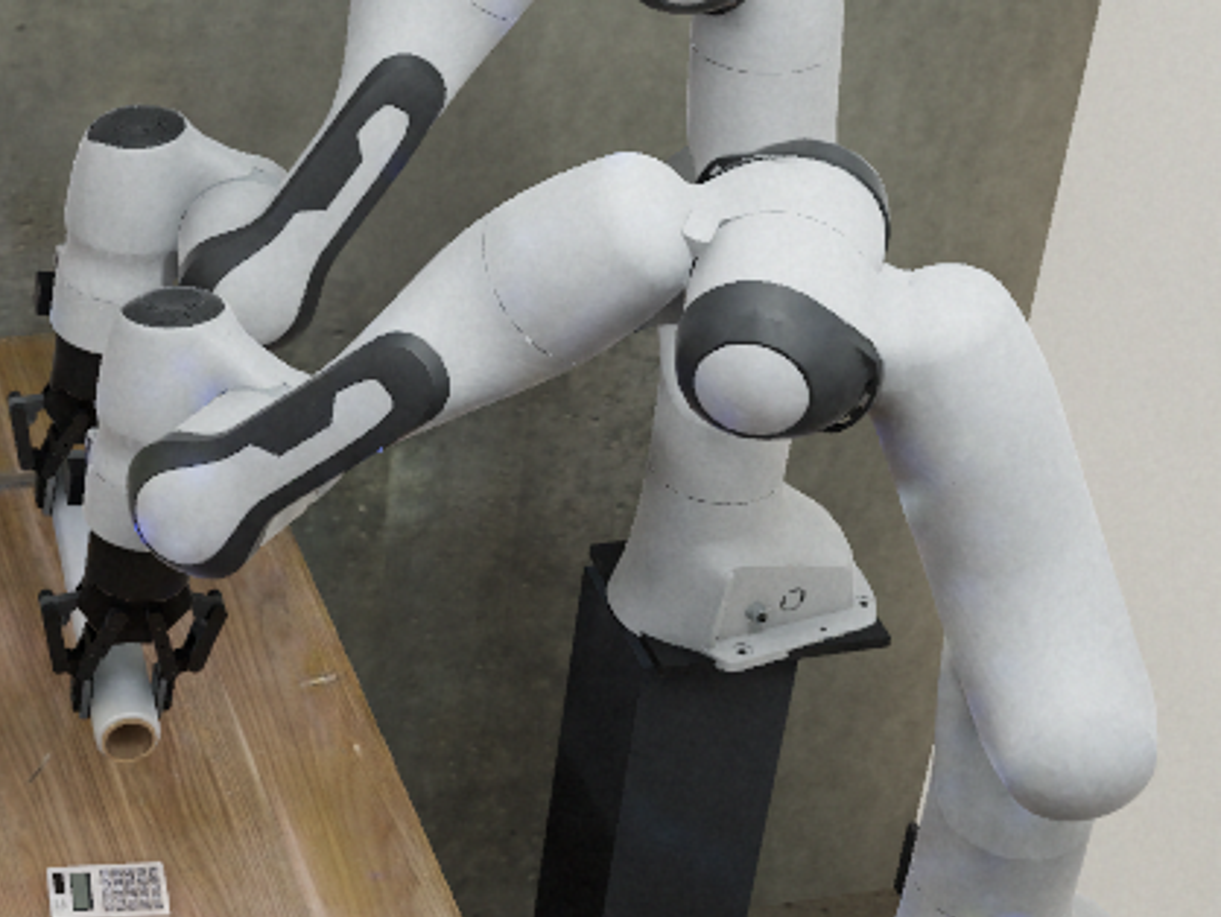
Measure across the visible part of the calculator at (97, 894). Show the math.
Actual size: about 8.4 cm
Endpoints: (50, 897), (166, 891)
Size in pixels = sqrt((166 - 50)^2 + (897 - 891)^2) = 116 px
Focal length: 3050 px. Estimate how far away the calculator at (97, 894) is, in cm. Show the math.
Distance = focal length * actual size / size in pixels = 3050 * 8.4 / 116 = 220.9 cm
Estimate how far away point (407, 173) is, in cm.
283.2
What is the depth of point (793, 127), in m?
2.215
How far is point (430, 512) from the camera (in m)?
3.072
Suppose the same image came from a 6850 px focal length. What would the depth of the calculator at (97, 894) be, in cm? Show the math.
Distance = focal length * actual size / size in pixels = 6850 * 8.4 / 116 = 496.0 cm
